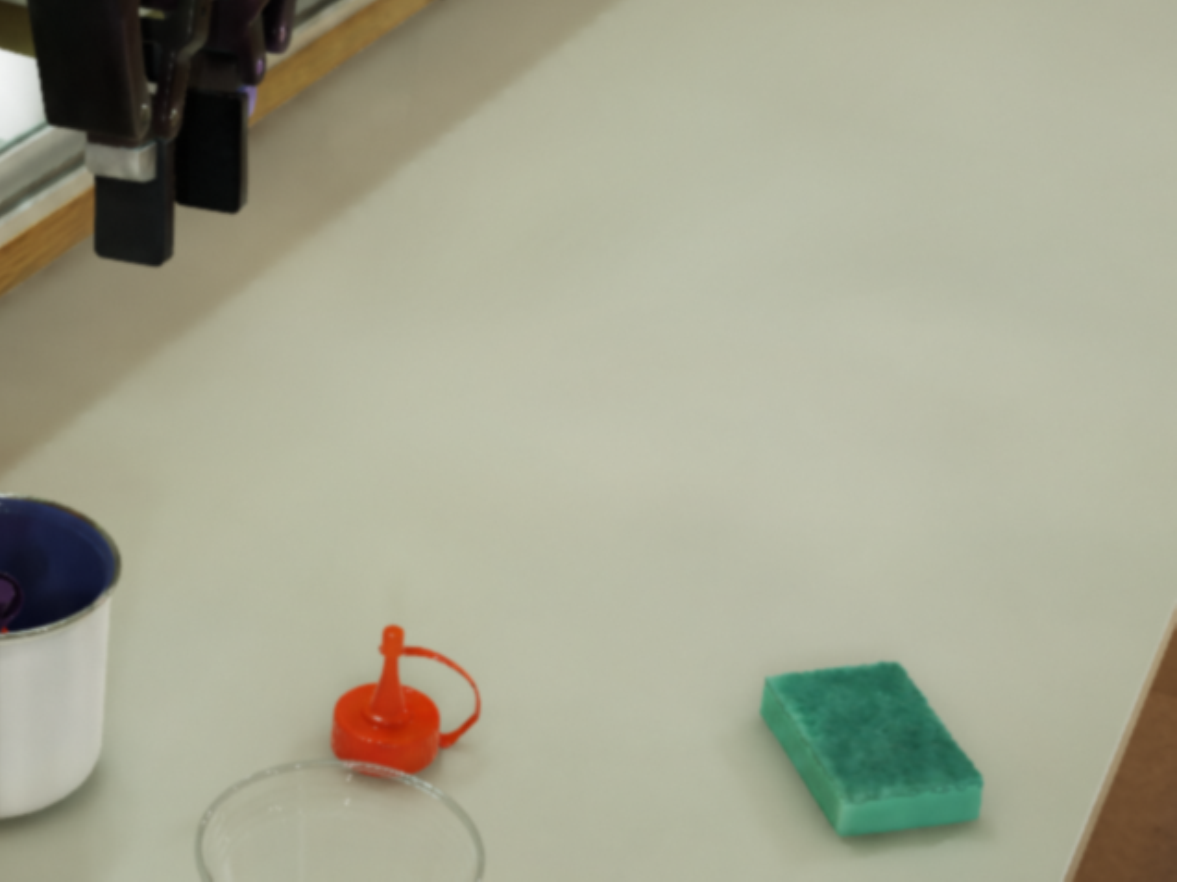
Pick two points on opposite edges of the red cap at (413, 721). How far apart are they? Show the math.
True size ≈ 4.3 cm
Edge pixels: (358, 686), (450, 745)
Size in the image = √((450 − 358)² + (745 − 686)²) = 109 px
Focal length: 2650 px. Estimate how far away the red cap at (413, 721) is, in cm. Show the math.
Depth = focal length × true size ÷ size in the image = 2650 × 4.3 ÷ 109 = 104.5 cm
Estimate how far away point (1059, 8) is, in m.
1.87
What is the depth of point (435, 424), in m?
1.27
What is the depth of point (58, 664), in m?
0.95
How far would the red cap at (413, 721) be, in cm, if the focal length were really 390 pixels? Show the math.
Depth = focal length × true size ÷ size in the image = 390 × 4.3 ÷ 109 = 15.4 cm
